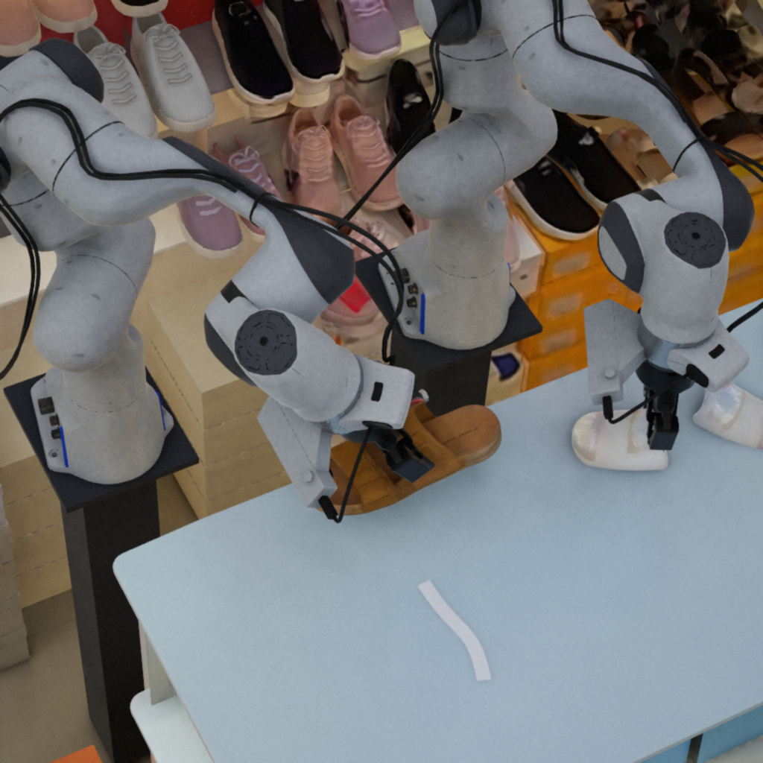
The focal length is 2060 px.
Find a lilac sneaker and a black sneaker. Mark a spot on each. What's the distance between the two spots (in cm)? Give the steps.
Lilac sneaker: at (360, 35), depth ≈ 339.9 cm
Black sneaker: at (244, 40), depth ≈ 334.2 cm
Gap across the image ≈ 18.8 cm
Depth gap = 339.9 - 334.2 = 5.7 cm
Total distance = √(gap across the image² + depth gap²) = √(18.8² + 5.7²) = 19.6 cm
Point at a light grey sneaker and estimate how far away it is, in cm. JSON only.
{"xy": [172, 74], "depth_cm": 328.6}
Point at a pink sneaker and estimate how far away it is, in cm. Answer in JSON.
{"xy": [310, 139], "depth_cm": 362.6}
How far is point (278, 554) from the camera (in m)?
2.404
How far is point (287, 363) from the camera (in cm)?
210.2
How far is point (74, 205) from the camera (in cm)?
223.3
